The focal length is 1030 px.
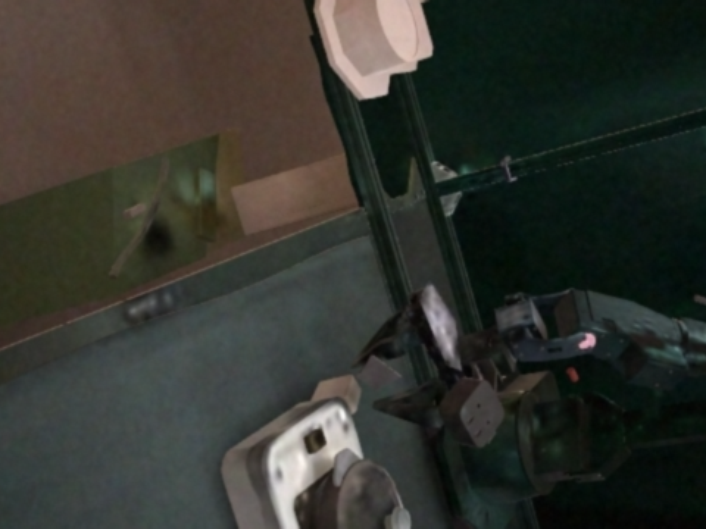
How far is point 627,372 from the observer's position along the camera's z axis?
0.937m

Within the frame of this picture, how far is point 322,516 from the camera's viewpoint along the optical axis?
0.895 meters

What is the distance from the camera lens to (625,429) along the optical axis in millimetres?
1170

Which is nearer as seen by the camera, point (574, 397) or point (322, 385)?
point (322, 385)

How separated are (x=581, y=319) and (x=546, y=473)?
0.344 meters

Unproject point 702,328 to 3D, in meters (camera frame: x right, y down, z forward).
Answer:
(0.332, 0.061, 0.969)

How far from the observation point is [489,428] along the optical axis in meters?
0.890

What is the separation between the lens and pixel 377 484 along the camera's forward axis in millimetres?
930

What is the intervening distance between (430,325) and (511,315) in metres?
0.076

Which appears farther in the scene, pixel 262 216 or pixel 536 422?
pixel 262 216

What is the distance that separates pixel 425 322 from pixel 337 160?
704mm

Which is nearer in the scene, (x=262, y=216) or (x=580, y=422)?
(x=580, y=422)

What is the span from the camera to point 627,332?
0.919 meters

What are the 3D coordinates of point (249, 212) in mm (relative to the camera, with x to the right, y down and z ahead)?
(-171, -86, 1711)

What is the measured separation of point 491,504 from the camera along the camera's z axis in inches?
49.15

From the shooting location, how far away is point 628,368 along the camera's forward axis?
3.072 ft

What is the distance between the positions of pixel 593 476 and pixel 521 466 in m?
0.083

